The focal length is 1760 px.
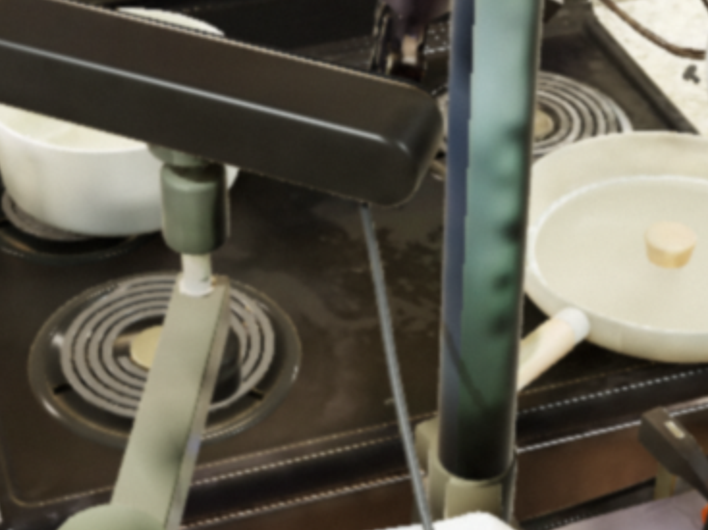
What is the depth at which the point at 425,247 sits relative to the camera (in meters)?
1.607

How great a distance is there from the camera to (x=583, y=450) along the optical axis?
148.0 centimetres

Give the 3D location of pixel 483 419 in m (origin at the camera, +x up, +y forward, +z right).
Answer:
(-0.055, 0.631, 0.046)

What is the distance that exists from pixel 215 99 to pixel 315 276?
99.8 centimetres

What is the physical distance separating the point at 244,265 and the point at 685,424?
410 millimetres

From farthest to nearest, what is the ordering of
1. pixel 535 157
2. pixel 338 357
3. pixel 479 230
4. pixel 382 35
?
pixel 535 157 > pixel 338 357 > pixel 382 35 > pixel 479 230

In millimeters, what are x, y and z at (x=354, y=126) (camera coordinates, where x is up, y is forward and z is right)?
(45, 565, 0)

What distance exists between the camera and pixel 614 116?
5.758ft

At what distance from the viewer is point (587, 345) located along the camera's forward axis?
1.502 m

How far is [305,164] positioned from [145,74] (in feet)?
0.202

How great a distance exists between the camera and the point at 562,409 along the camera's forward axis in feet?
4.715

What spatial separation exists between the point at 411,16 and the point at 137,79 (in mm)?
794

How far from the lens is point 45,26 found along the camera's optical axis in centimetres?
60.3

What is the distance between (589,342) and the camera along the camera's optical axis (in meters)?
1.506

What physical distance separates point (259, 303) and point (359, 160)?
974mm

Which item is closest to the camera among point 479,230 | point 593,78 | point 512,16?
point 512,16

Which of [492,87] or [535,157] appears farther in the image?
[535,157]

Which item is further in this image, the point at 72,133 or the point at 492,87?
the point at 72,133

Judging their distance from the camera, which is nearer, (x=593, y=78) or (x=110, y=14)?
(x=110, y=14)

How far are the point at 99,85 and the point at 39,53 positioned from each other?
0.024 m

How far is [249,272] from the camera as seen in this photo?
1.576 m

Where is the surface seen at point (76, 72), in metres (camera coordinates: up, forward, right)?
(0.065, 0.592, -0.094)

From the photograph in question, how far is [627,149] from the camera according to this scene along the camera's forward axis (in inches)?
64.85
